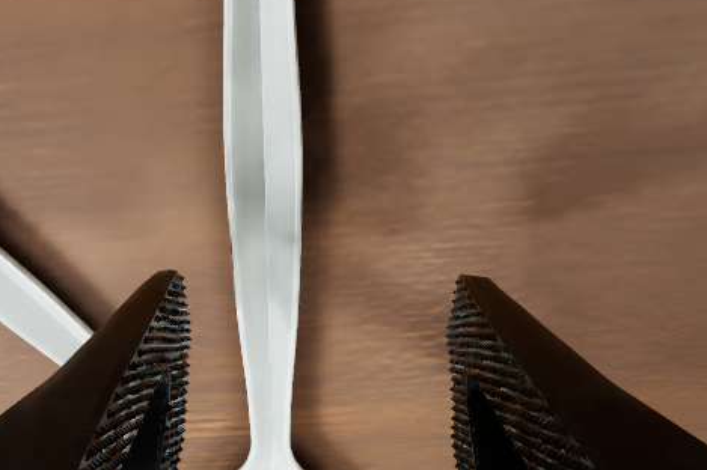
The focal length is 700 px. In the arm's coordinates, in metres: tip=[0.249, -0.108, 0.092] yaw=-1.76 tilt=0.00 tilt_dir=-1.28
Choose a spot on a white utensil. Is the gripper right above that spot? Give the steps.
White utensil: pixel (255, 261)
Spot straight below the gripper: (316, 257)
Offset right in the picture ≈ -0.011 m
Offset up in the picture ≈ 0.002 m
Picture right, in the arm's axes = (cos(yaw), sin(yaw)) = (cos(-1.76), sin(-1.76)) = (-0.188, -0.982)
Picture up, in the arm's axes = (-sin(yaw), cos(yaw)) = (0.982, -0.188)
Move = offset right * picture right + offset up * picture up = -0.011 * (-0.188, -0.982) + 0.002 * (0.982, -0.188) = (0.004, 0.010) m
Target = tip + move = (0.249, -0.108) + (0.004, 0.010) = (0.253, -0.098) m
Length of the move = sqrt(0.004^2 + 0.010^2) = 0.011 m
Lined up (within 0.02 m)? 0.011 < 0.02, so yes
